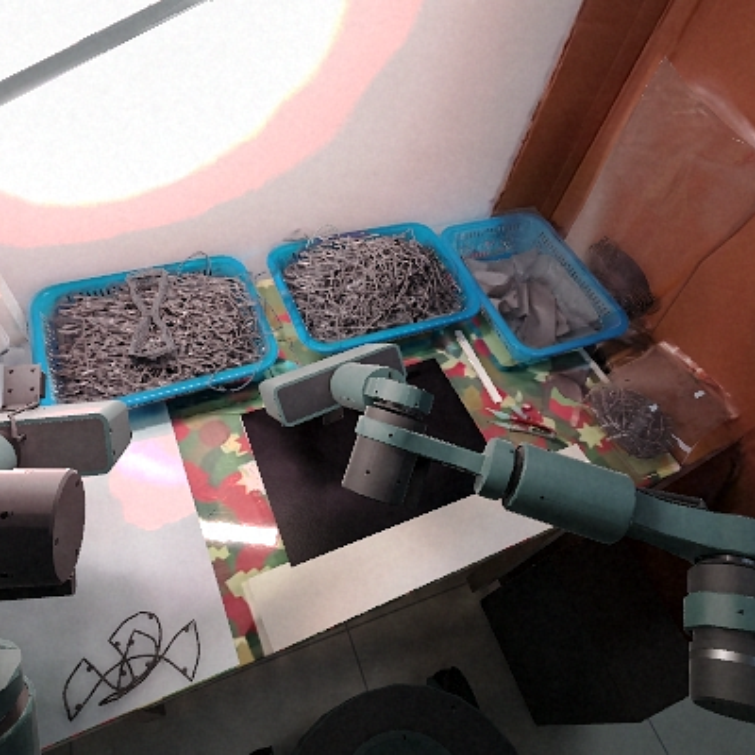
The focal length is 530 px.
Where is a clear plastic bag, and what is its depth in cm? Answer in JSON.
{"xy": [671, 161], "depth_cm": 71.7}
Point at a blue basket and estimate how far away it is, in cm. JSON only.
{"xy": [616, 316], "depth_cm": 81.9}
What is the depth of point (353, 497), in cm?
65.3
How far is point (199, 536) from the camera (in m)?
0.605
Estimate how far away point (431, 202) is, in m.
0.861
